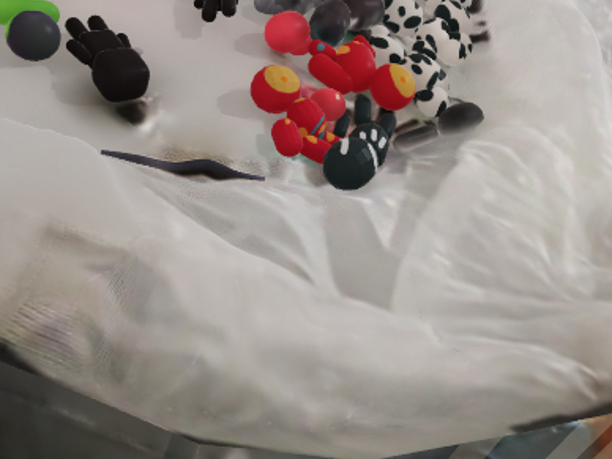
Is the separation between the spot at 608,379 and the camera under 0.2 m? no
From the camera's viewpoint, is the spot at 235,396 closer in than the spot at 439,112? yes
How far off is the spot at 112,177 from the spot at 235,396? 0.075 m
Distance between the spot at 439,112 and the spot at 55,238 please 0.218 m
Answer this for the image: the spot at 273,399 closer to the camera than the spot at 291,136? yes
